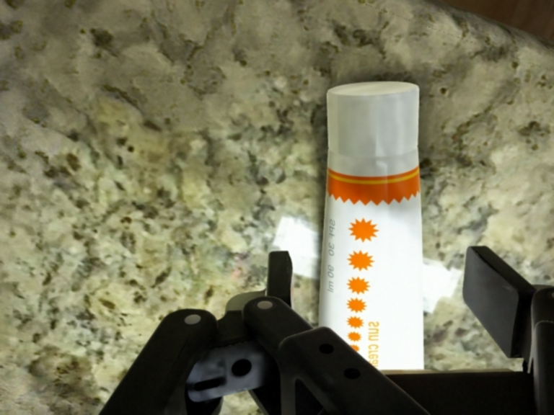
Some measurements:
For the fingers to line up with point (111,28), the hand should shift 10.2 centimeters to the left.
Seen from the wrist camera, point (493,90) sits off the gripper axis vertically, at 6.1 centimeters up.
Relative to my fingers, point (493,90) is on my right.
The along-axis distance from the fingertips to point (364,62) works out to 4.0 centimeters.
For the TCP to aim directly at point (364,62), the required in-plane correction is 0.0 centimeters to the left and 7.2 centimeters up.
